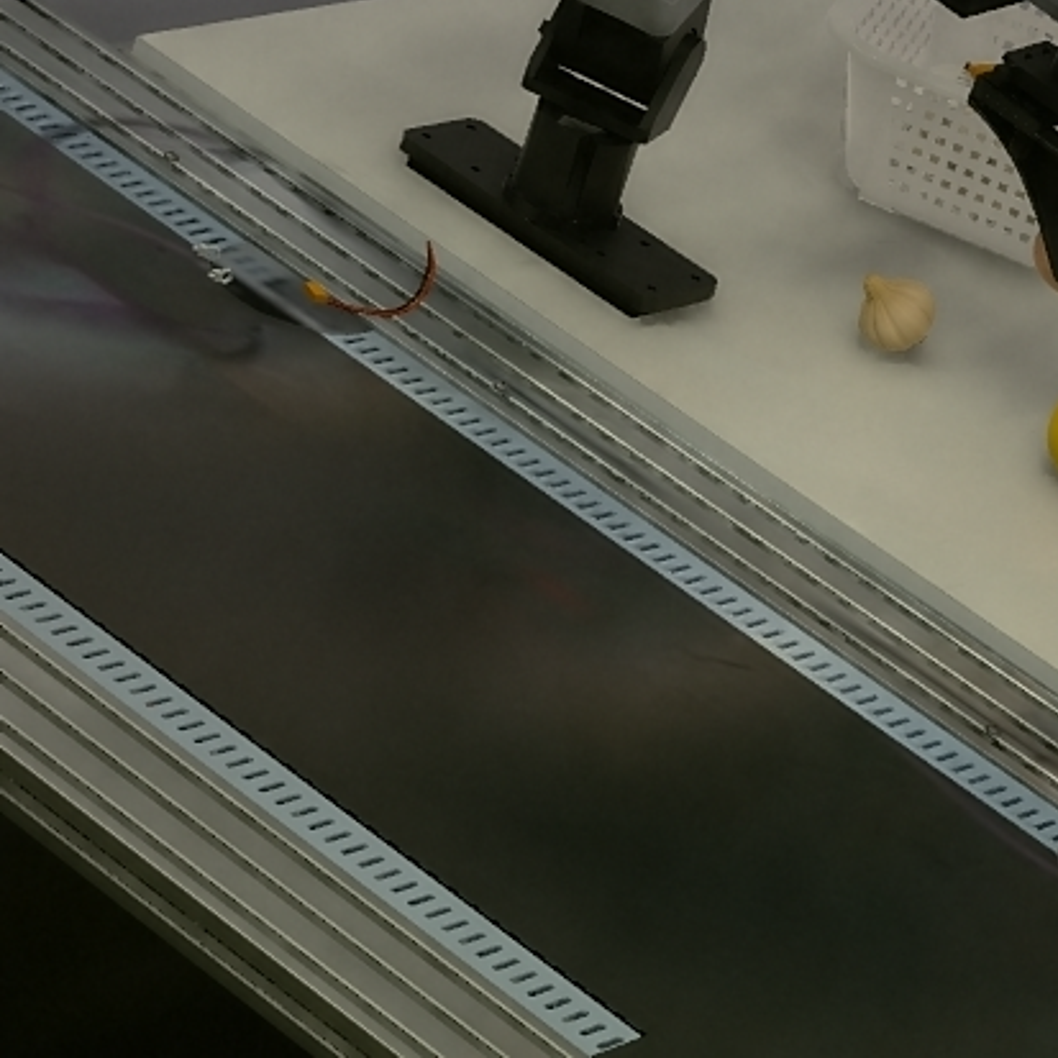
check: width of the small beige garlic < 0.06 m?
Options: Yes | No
Yes
